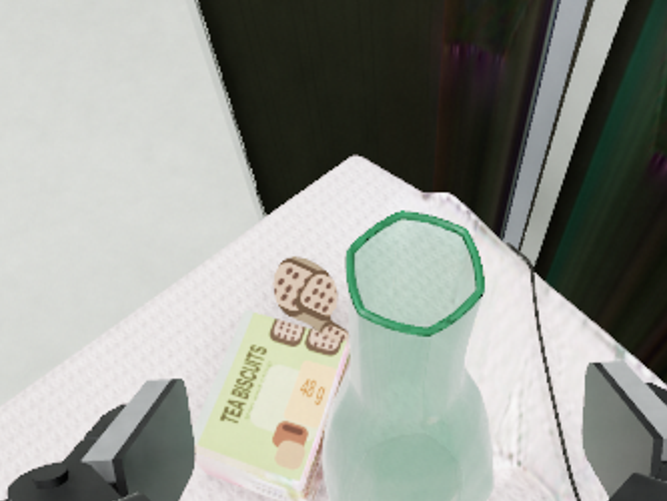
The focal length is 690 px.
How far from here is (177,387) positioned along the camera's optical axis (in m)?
0.14

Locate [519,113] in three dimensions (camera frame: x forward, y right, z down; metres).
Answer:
(0.780, 0.210, -0.149)

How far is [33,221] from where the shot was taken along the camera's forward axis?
1.50 m

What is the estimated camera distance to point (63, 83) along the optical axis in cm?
169.8

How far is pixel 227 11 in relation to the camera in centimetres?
83.0

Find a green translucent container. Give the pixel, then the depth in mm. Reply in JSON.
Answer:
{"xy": [413, 461], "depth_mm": 275}

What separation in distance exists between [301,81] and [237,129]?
15.5 centimetres

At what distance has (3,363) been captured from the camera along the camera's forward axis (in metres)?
1.33

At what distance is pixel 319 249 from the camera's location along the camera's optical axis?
525 mm

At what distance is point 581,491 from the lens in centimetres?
41.1

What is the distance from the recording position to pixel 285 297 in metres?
0.46

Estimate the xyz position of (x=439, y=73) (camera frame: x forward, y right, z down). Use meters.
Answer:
(0.781, 0.119, -0.189)
